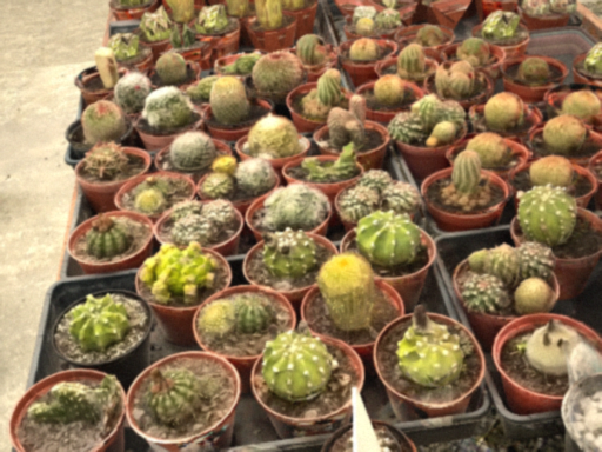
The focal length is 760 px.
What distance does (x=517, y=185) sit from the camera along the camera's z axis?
906mm

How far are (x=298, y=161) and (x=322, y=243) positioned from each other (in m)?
0.191

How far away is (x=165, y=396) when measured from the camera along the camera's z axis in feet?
2.128

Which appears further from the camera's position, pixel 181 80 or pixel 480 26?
pixel 480 26

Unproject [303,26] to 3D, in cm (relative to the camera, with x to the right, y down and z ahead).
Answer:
(0.6, -37.9, 144.4)

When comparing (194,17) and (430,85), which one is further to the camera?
(194,17)

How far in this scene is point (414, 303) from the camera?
0.821 meters

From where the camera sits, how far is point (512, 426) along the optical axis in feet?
2.201

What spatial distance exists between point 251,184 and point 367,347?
0.307 m

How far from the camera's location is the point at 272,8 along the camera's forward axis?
1350 millimetres

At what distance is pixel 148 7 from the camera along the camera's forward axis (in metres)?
1.488

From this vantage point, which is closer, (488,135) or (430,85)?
(488,135)

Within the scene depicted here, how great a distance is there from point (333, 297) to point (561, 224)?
0.254 m

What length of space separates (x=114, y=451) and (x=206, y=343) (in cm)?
12.7

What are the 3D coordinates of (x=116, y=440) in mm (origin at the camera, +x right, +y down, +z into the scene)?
(-161, 188, 664)

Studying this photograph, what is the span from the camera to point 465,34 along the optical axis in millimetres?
1419

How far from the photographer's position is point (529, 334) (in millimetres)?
711
